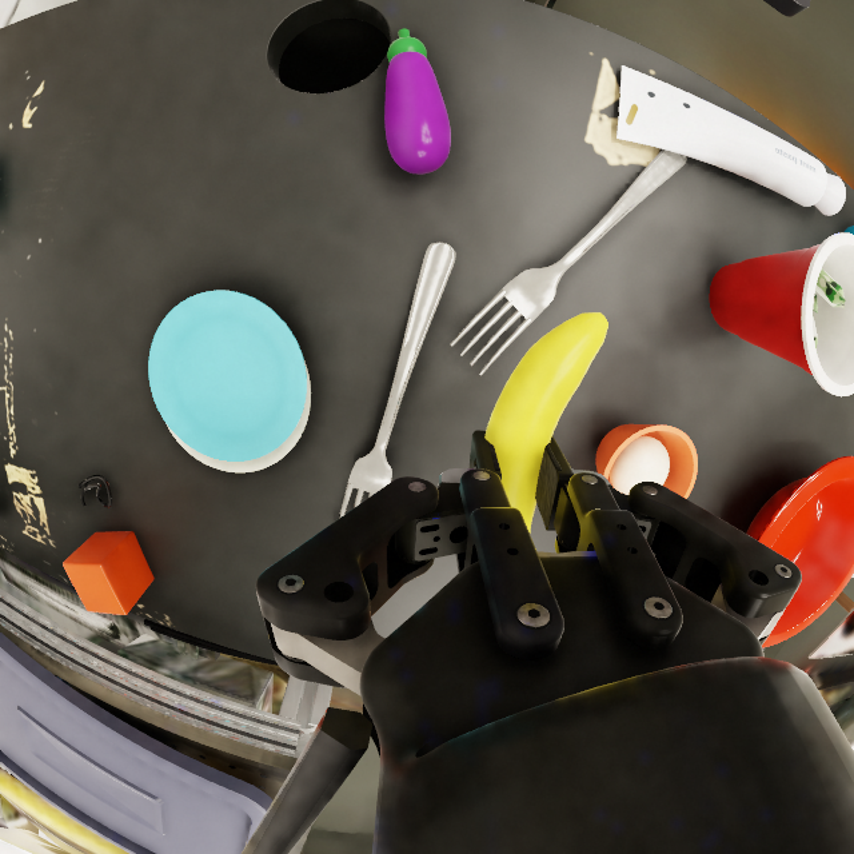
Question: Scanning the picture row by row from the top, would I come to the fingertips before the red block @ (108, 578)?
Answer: Yes.

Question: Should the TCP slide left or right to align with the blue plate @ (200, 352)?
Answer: Left.

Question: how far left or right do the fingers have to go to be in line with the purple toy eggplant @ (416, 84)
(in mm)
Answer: Left 38 mm.

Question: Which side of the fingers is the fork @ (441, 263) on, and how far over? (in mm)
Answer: Left 26 mm.

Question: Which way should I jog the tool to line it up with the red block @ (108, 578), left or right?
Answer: Left.

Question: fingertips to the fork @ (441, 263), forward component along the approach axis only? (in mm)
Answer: 83 mm.

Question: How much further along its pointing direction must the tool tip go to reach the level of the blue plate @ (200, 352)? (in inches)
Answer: 2.6 in.

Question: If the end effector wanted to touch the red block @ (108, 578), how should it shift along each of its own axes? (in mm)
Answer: Left 247 mm, then down 108 mm, then forward 15 mm.

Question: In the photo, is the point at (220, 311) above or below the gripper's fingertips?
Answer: Above.

